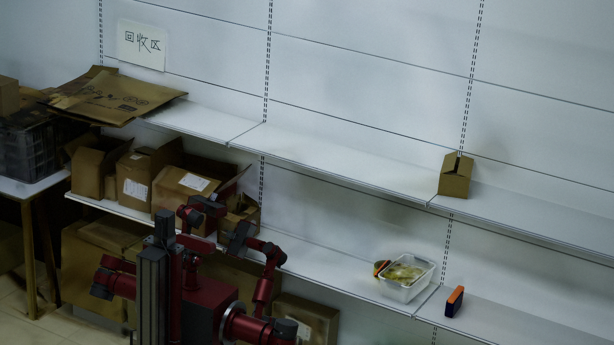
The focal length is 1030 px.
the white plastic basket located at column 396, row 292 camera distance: 4.13 m
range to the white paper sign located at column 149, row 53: 4.65 m
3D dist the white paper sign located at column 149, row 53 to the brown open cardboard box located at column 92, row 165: 0.58 m
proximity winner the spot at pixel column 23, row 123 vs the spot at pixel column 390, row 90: the spot at pixel column 390, row 90
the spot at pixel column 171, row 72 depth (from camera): 4.64 m
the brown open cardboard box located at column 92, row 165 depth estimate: 4.72 m
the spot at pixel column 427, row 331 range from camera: 4.42 m
